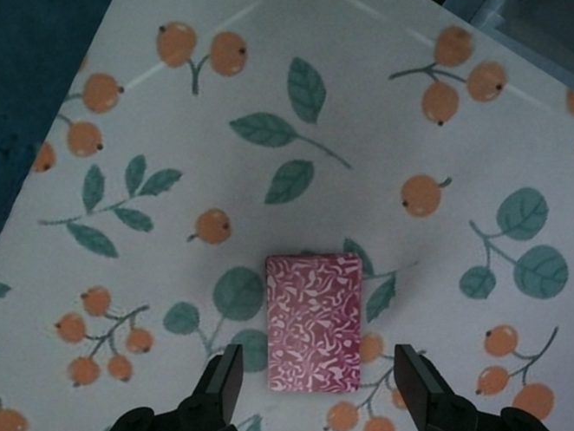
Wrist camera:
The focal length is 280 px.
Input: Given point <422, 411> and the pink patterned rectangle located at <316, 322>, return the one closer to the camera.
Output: point <422, 411>
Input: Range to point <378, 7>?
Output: roughly 16 centimeters
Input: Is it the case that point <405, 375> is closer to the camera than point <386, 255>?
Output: yes
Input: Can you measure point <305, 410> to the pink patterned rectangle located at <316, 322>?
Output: roughly 6 centimeters
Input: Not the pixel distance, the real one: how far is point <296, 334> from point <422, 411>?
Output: roughly 8 centimeters
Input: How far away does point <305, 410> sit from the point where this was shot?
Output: roughly 18 centimeters
